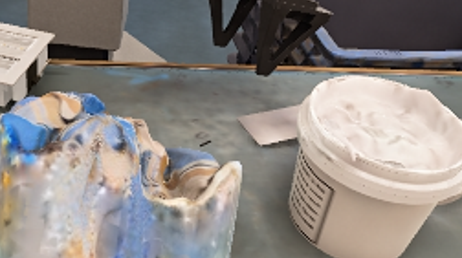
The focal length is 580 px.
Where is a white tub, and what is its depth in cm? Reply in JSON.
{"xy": [395, 167], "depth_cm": 38.3}
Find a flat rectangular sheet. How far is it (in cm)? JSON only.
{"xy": [279, 127], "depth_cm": 57.7}
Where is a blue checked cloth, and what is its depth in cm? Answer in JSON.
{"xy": [19, 238], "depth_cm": 31.1}
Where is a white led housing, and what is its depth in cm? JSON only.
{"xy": [11, 53], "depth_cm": 57.6}
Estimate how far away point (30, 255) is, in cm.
30.9
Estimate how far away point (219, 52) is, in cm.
231.4
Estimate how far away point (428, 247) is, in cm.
47.1
